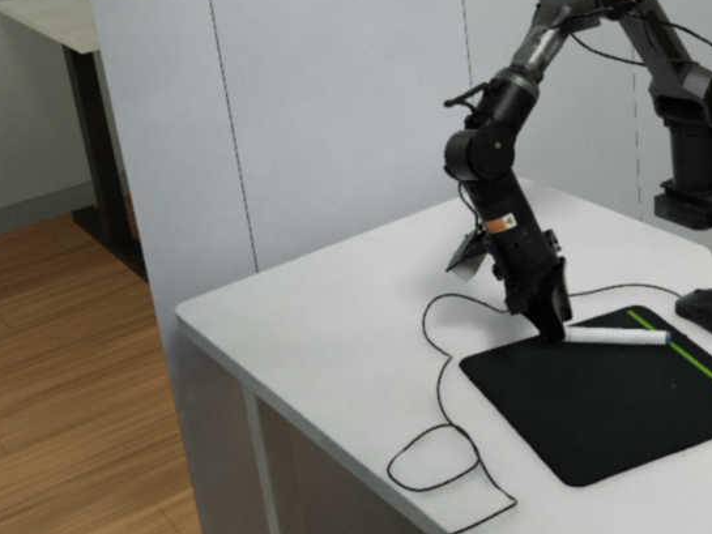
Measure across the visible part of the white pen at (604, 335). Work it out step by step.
Actual span ≈ 7.8 cm
Edges: (569, 334), (637, 337)
Span in the image = √((637 - 569)² + (337 - 334)²) = 68 px
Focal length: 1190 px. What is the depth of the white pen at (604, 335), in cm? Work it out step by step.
Depth = focal length · actual span / span in the image = 1190 · 7.8 / 68 = 136.5 cm
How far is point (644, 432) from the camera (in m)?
1.202
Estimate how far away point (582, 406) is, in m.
1.256
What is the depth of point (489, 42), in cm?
185.5
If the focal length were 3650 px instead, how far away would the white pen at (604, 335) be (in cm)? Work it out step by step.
Depth = focal length · actual span / span in the image = 3650 · 7.8 / 68 = 418.7 cm
